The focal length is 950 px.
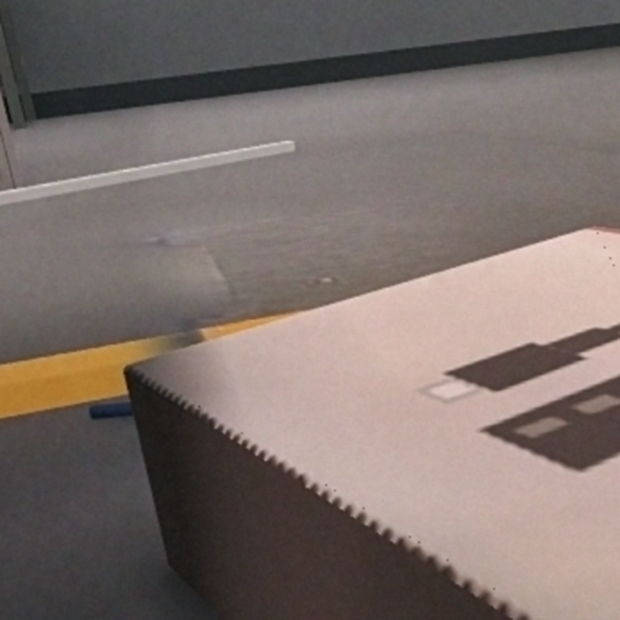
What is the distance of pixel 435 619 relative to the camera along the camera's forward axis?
0.439 feet

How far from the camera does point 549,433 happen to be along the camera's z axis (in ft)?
0.548

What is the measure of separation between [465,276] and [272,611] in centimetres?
12.9

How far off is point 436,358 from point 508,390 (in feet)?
0.095

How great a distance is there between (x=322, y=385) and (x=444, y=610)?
8.5 cm

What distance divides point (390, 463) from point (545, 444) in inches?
1.10

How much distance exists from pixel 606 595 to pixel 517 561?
15mm

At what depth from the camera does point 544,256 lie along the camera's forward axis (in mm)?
297

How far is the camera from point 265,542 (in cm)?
18.8

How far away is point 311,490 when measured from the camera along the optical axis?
162mm

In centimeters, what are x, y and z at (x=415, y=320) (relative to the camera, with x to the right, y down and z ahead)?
(2.8, 0.3, 24.8)

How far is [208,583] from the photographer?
0.232 m

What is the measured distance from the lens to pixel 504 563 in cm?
12.7

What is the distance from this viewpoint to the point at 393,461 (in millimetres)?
166

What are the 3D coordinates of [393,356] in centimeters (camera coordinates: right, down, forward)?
(2.0, 1.1, 22.2)

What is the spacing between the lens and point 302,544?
17.1 centimetres

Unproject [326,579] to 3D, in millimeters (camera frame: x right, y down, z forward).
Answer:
(3, 48, 166)
